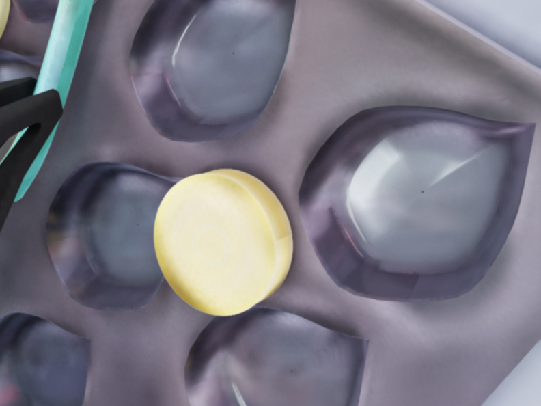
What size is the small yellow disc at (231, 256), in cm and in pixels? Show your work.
Actual size: about 5.5 cm
Edges: (185, 178), (259, 302)
Apparent size = sqrt((259 - 185)^2 + (302 - 178)^2) = 144 px
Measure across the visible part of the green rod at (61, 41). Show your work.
Actual size: about 1.4 cm
Edges: (49, 38), (81, 47)
Apparent size = sqrt((81 - 49)^2 + (47 - 38)^2) = 33 px
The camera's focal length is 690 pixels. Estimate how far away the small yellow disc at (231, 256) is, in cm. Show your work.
Depth = focal length * actual size / apparent size = 690 * 5.5 / 144 = 26.4 cm
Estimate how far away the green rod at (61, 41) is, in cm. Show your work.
Depth = focal length * actual size / apparent size = 690 * 1.4 / 33 = 29.3 cm
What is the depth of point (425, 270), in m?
0.259
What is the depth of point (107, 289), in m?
0.340
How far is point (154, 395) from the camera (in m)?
0.312
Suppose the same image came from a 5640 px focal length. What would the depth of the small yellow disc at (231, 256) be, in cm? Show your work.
Depth = focal length * actual size / apparent size = 5640 * 5.5 / 144 = 215.4 cm
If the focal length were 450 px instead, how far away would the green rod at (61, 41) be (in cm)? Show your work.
Depth = focal length * actual size / apparent size = 450 * 1.4 / 33 = 19.1 cm
